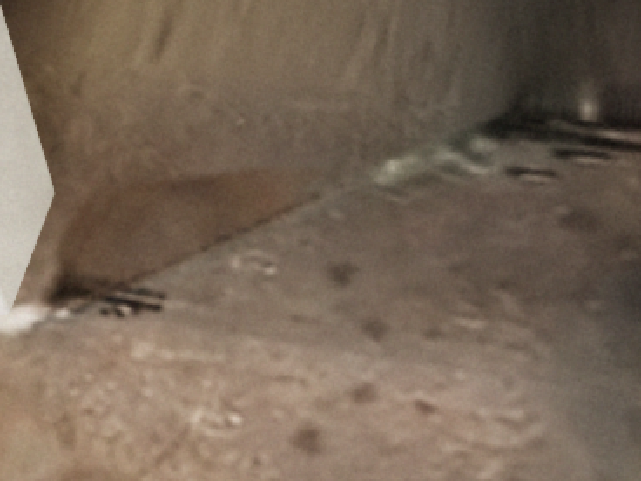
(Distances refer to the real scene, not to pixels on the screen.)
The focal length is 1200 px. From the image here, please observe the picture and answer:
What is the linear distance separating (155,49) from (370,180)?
0.178 metres

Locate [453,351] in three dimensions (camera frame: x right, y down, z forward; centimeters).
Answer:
(7.4, 6.2, 68.0)

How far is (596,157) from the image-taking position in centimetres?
75.3

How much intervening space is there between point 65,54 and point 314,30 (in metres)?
0.169

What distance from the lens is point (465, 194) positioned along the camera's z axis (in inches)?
29.06

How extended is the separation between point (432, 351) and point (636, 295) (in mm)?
122

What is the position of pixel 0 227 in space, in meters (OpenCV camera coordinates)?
(-0.174, -0.007, 0.647)

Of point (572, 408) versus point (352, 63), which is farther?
point (352, 63)

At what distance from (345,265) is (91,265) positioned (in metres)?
0.151

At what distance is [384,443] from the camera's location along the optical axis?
25.55 inches

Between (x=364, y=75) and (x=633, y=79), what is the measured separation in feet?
0.562

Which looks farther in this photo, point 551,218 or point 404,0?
point 404,0

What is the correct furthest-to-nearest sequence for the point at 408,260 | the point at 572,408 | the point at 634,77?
the point at 634,77 → the point at 408,260 → the point at 572,408

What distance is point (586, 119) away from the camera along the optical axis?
77.0cm

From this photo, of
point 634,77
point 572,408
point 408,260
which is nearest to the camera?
point 572,408

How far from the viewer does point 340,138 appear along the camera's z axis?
761mm

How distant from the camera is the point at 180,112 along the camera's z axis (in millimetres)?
772

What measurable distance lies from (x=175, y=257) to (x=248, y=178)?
0.233 feet

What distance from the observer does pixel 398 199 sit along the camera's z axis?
73.6 centimetres

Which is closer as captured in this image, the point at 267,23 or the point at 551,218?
the point at 551,218

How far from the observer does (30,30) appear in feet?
2.663

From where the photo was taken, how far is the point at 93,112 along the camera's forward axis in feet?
2.534

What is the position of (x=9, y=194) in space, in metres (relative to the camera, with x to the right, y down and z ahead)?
(-0.171, -0.025, 0.652)
